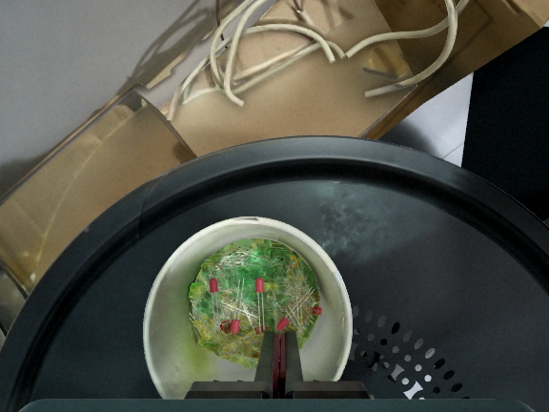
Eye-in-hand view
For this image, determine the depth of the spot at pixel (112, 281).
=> about 28.8 centimeters
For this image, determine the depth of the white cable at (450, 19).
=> about 32.3 centimeters
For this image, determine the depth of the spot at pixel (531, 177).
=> about 105.7 centimeters
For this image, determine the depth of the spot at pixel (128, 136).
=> about 57.9 centimeters
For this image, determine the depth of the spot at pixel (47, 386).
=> about 28.8 centimeters
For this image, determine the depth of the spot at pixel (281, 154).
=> about 27.6 centimeters
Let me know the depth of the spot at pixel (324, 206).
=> about 28.6 centimeters
